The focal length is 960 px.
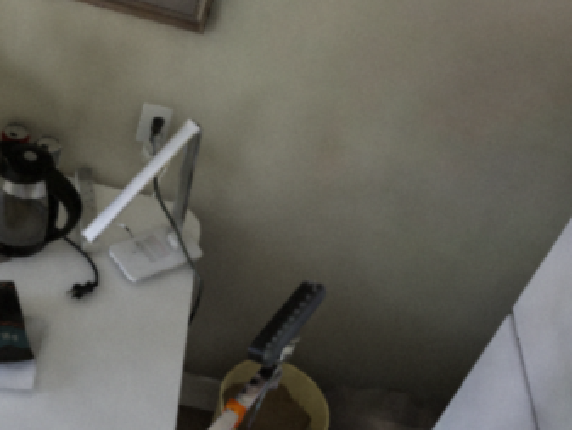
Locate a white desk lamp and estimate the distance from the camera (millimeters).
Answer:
[162, 158], 1921 millimeters

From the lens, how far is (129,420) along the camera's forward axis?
1844 mm

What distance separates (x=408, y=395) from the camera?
277.7 cm

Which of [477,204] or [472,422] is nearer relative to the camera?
[472,422]

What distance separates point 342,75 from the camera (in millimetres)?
2066

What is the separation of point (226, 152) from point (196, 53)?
0.904 feet

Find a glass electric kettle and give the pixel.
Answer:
(29, 182)

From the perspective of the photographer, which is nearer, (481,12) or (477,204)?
(481,12)

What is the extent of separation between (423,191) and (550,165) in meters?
0.293

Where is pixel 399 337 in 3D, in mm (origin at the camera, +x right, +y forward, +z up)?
(302, 2630, -323)

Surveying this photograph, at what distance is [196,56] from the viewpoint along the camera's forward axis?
2039 mm

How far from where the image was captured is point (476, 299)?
2526 mm

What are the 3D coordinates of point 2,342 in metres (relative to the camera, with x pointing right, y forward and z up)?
(-0.531, 1.804, -0.237)

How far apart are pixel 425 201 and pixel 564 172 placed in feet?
1.057

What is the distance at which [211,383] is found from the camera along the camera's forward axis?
2.755 m

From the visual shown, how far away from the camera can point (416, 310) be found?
8.389ft

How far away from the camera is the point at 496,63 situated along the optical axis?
2039 millimetres

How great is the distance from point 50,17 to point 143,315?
2.154 feet
